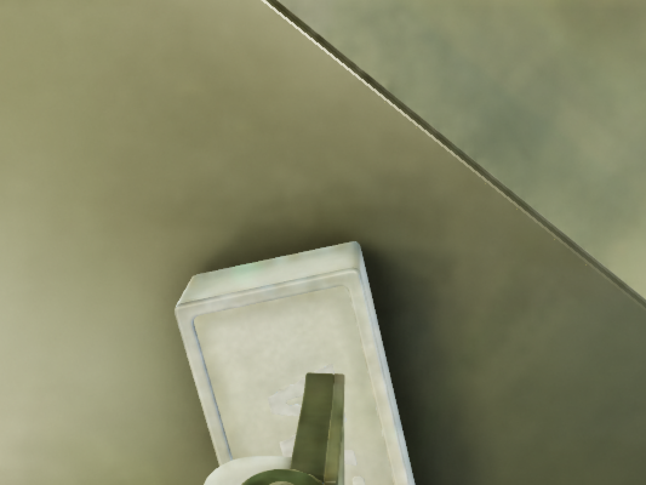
Verify: the spot at (555, 268) has smaller depth from the camera than the spot at (452, 130). Answer yes or no. yes
Verify: the spot at (330, 20) has smaller depth from the camera than the spot at (293, 252). Answer yes or no. no
Straight-line distance, the spot at (57, 182) to the spot at (148, 98)? Round it. It's about 4 centimeters.
how far away is the spot at (57, 182) from the camera in this shot
Round it. Looks like 26 centimeters.
Let me know the depth of the spot at (35, 35). Round it. It's about 24 centimeters away.
Range to the spot at (148, 98)? Round it. Approximately 25 centimeters.
